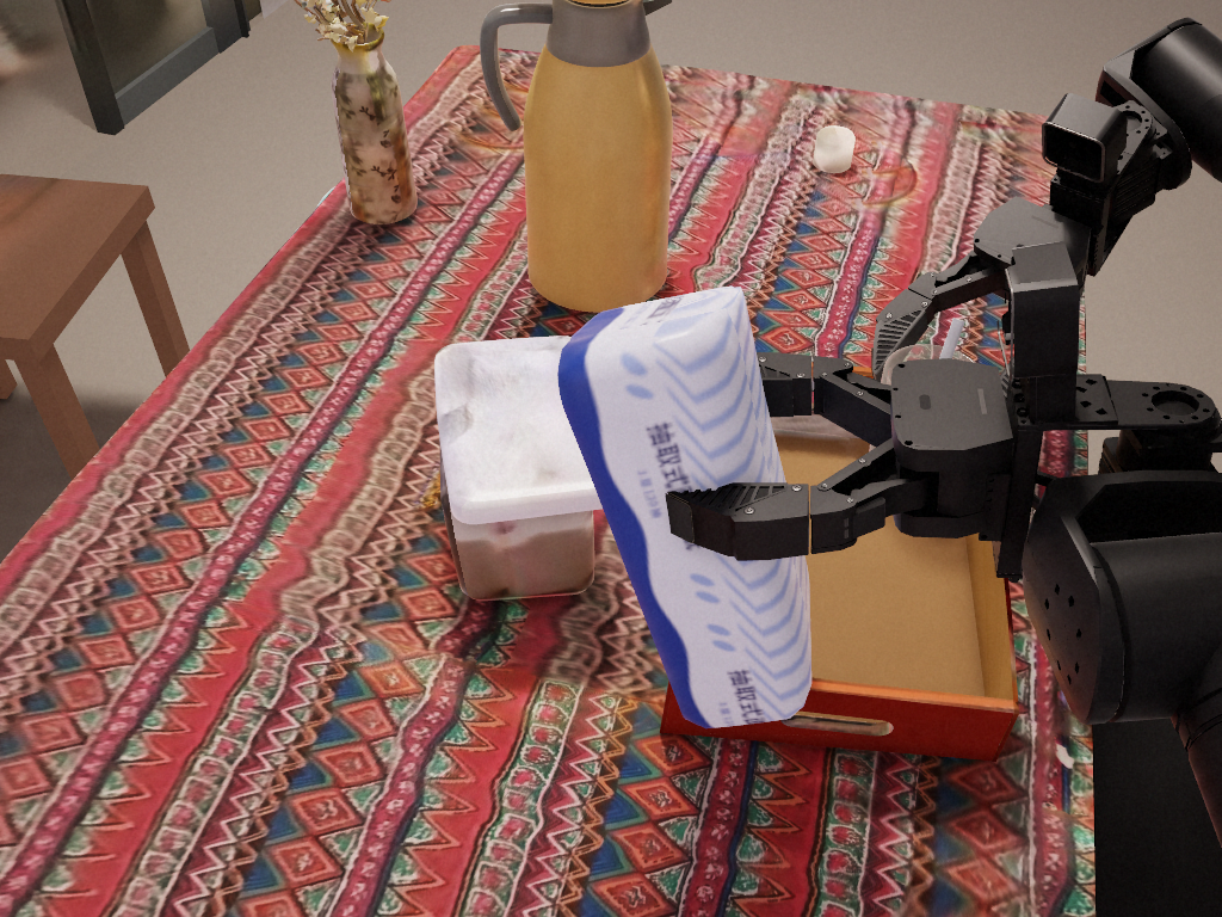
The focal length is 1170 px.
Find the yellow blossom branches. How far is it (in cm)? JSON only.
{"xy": [334, 30], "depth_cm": 103.8}
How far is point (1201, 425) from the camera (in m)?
0.531
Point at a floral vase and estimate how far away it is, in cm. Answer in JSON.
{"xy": [355, 92], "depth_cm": 110.6}
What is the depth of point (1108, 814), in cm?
119.2
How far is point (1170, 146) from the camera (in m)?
0.887
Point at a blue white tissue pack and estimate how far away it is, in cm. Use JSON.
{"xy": [637, 410], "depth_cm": 53.9}
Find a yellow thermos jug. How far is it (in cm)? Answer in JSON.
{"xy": [569, 115], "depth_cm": 97.3}
